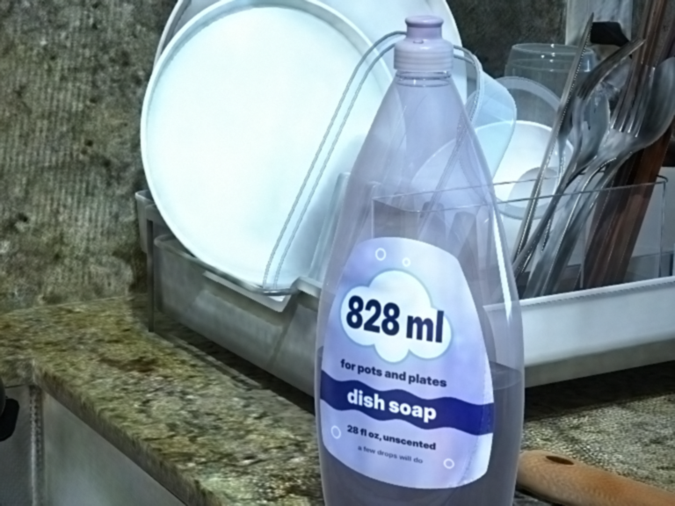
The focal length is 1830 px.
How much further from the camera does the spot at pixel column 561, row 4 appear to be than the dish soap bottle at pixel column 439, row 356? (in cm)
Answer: 68.3
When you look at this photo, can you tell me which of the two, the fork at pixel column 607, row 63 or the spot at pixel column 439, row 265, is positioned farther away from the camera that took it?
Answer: fork at pixel column 607, row 63
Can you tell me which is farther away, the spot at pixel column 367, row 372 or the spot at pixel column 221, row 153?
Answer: spot at pixel column 221, row 153
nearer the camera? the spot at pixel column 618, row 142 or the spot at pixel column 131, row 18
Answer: spot at pixel column 618, row 142
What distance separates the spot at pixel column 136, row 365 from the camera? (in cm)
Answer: 127.8
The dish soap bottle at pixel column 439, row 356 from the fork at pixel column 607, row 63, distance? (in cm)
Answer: 26.8
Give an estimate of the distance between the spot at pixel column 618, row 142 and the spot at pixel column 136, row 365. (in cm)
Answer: 37.4
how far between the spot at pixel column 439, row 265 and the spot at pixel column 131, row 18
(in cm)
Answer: 57.1
